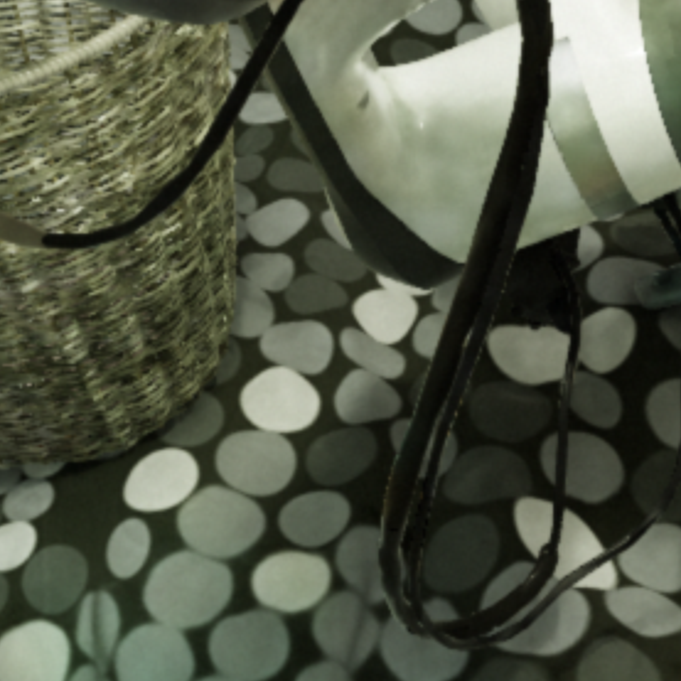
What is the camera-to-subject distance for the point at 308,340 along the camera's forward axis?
107.7cm

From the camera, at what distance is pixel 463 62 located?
2.660 ft

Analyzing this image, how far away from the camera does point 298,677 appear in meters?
0.939

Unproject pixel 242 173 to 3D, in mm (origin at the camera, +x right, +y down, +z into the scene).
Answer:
(-63, -107, 1206)

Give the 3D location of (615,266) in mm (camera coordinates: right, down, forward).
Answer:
(166, -44, 1123)

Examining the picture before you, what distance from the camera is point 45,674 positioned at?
0.985 meters

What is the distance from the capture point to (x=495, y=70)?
0.799 meters

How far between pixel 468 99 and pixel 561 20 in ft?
0.169

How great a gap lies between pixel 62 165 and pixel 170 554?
228 mm

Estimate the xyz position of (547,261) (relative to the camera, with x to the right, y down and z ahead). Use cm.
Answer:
(10.2, -3.9, 92.0)

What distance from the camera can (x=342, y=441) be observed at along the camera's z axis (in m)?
1.031

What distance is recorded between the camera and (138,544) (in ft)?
3.266

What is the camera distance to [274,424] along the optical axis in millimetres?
1040

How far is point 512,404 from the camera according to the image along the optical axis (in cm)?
103.8
